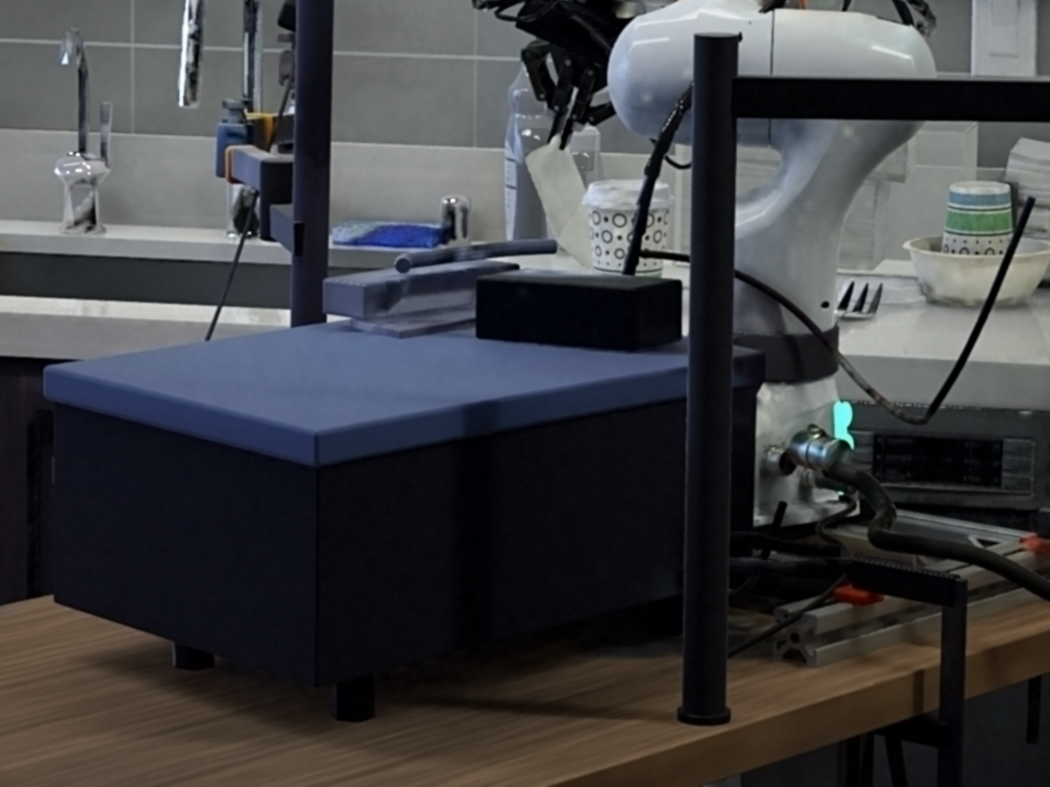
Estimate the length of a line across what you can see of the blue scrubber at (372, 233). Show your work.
Actual size ≈ 11.8 cm
Endpoints: (332, 232), (440, 236)
Size in pixels = √((440 - 332)² + (236 - 232)²) = 108 px
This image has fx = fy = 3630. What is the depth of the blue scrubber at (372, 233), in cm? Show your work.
Depth = focal length × actual size / size in pixels = 3630 × 11.8 / 108 = 396.6 cm
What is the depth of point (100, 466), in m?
2.470
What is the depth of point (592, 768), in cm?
227.3
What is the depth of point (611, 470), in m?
2.520
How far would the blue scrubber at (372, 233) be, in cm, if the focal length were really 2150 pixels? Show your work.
Depth = focal length × actual size / size in pixels = 2150 × 11.8 / 108 = 234.9 cm
